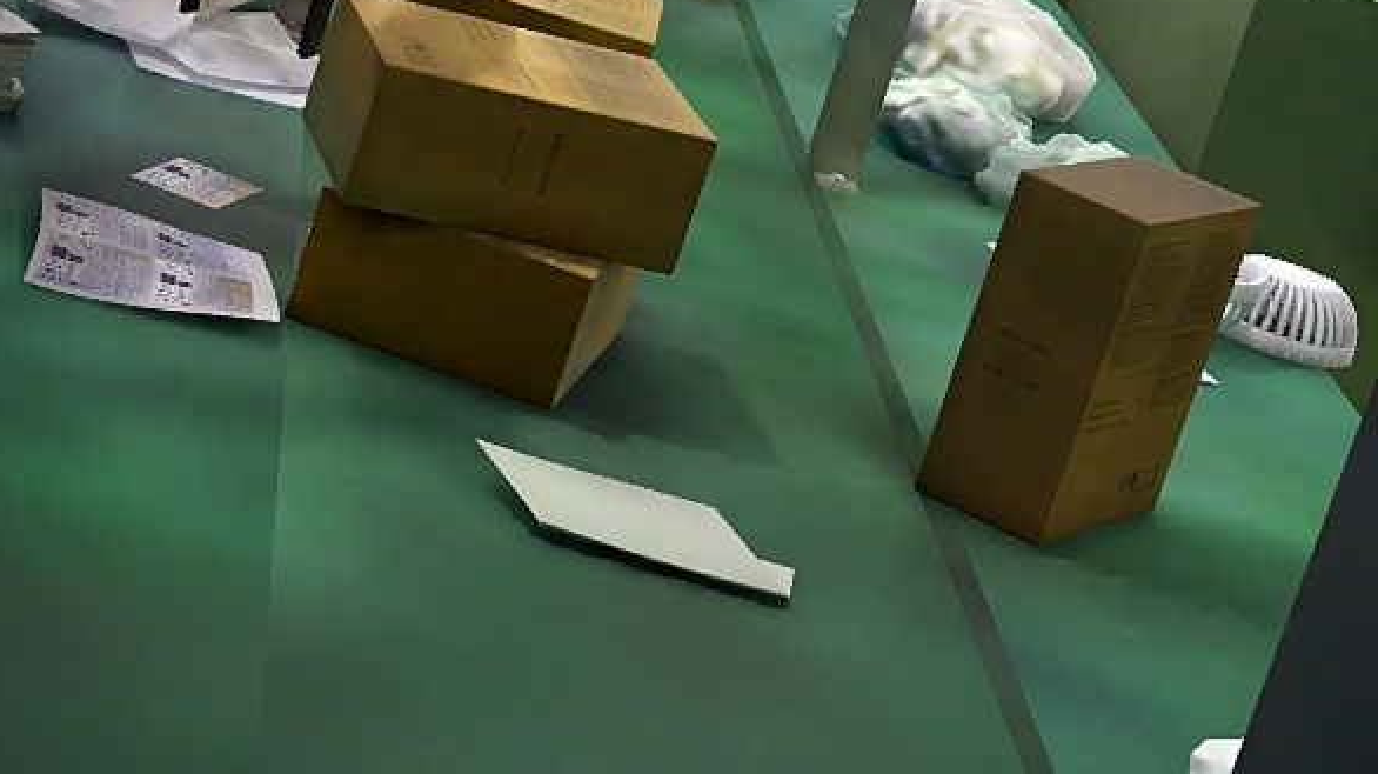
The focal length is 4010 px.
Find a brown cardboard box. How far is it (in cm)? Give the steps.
Pixel: (443, 118)
Opposite edges: (310, 86), (705, 179)
Span in pixels = √((705 - 310)² + (179 - 86)²) = 406 px
Real span ≈ 26.0 cm
Depth = focal length · real span / span in pixels = 4010 · 26.0 / 406 = 256.8 cm
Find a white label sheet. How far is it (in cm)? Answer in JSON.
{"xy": [266, 292], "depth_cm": 242.2}
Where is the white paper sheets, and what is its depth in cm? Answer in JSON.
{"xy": [144, 22], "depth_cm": 295.2}
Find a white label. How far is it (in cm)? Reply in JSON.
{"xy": [189, 182], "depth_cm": 263.7}
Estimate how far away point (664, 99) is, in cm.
245.2
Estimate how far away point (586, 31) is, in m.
3.035
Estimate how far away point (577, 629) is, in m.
2.055
